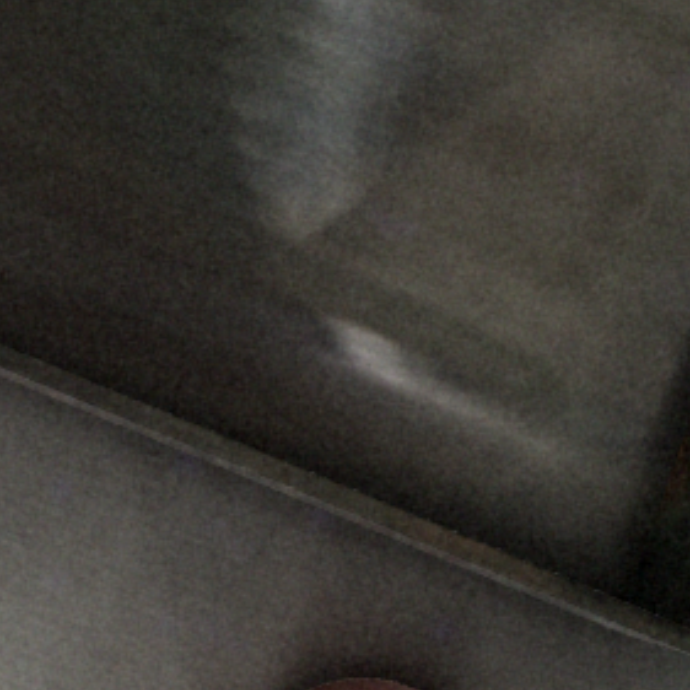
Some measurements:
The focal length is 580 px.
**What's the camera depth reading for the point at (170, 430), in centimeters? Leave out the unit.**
14.4

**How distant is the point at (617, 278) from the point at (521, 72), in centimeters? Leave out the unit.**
7.7

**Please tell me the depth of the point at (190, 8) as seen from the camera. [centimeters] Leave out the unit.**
21.7

